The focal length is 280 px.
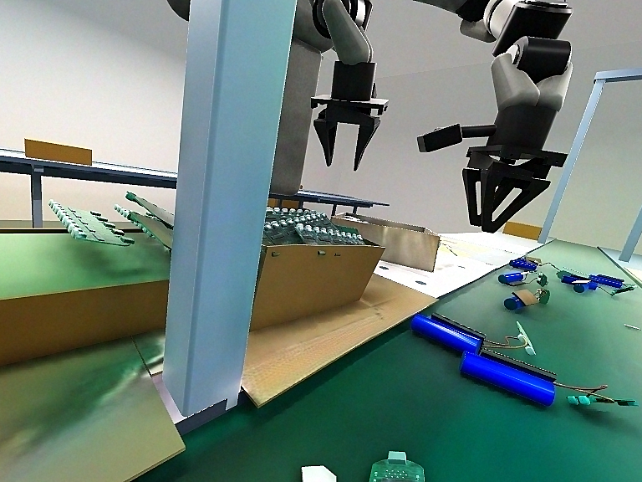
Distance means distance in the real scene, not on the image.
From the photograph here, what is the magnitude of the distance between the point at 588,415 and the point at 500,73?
36.0 centimetres

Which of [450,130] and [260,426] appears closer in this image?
[260,426]

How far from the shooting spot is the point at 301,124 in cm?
54.2

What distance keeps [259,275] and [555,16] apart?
444 millimetres

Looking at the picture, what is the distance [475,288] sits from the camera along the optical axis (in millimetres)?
589

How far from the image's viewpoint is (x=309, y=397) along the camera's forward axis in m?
0.201

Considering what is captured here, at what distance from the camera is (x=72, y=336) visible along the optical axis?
0.567 feet

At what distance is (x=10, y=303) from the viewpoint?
0.479 ft

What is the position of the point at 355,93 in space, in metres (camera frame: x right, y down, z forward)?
(0.043, -0.198, 0.378)

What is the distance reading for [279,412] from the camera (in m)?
0.182

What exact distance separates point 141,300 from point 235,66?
0.177 meters

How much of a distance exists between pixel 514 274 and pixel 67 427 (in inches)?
30.94

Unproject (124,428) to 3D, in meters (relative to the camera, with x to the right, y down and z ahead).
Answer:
(-0.102, 0.096, 0.134)

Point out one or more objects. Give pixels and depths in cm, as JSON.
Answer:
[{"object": "brown cardboard sheet", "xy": [302, 346], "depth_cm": 23.8}, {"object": "carton", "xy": [53, 314], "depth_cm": 16.2}, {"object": "cardboard box", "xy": [306, 289], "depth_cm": 28.2}]

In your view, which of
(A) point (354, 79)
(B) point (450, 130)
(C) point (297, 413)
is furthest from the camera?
(A) point (354, 79)

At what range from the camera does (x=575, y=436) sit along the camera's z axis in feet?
0.743

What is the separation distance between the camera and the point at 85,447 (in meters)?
0.121

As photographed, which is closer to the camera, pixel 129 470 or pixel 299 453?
pixel 129 470
